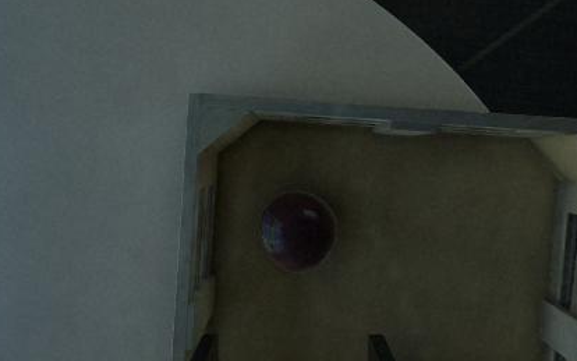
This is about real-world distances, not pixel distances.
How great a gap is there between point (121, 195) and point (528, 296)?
12.92 inches

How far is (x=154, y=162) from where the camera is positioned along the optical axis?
26.8cm

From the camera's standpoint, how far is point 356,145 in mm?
254

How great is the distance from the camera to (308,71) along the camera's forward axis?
256 millimetres

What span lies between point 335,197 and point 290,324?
0.106 metres

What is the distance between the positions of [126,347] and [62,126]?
0.607 feet

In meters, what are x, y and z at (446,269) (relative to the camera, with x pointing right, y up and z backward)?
(0.123, -0.068, -0.260)

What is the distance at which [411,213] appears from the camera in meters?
0.258

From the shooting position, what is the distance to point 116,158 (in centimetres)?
26.8

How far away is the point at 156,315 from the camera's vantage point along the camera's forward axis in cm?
27.9

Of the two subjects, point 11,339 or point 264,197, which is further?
point 11,339

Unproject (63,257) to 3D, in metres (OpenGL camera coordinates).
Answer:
(-0.180, -0.060, -0.278)

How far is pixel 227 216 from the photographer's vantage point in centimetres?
26.4

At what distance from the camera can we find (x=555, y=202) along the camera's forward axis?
0.828 ft

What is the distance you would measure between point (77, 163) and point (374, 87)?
243 millimetres

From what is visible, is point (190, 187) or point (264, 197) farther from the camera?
point (264, 197)

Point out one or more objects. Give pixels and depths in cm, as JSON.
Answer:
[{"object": "dark purple plum", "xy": [286, 220], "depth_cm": 21.3}]

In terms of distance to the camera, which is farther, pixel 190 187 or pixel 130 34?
pixel 130 34
